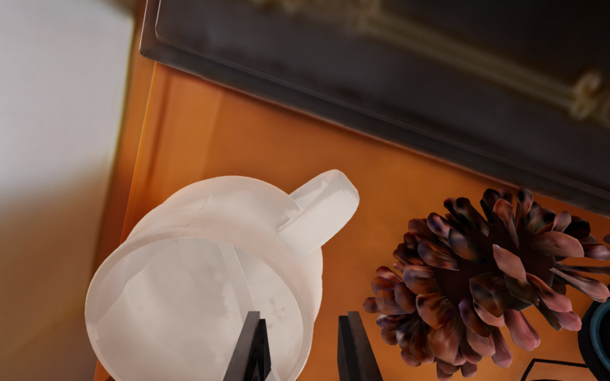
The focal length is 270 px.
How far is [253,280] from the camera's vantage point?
0.168m

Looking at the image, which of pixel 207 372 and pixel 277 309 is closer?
pixel 207 372

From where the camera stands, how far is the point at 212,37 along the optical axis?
78 millimetres

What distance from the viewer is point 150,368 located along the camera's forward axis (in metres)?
0.108

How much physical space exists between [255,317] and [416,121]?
81 mm

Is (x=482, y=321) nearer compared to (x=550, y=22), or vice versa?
(x=550, y=22)

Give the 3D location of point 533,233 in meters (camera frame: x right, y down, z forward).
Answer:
(0.089, 0.017, 0.105)

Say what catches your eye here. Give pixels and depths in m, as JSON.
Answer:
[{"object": "brown pine cone", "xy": [441, 314], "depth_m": 0.111}]

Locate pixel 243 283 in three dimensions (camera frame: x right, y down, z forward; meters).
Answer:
(-0.029, 0.043, 0.125)

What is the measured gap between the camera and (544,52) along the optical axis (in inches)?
3.11

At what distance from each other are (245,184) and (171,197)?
0.033 meters

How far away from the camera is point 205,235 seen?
0.083 meters

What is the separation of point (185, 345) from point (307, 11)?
0.147 metres

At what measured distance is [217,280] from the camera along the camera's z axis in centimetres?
16.6

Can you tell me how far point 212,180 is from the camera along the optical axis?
12.3cm

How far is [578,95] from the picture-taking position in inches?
3.23

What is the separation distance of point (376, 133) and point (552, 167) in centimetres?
5.7

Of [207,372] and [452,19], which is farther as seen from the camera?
[207,372]
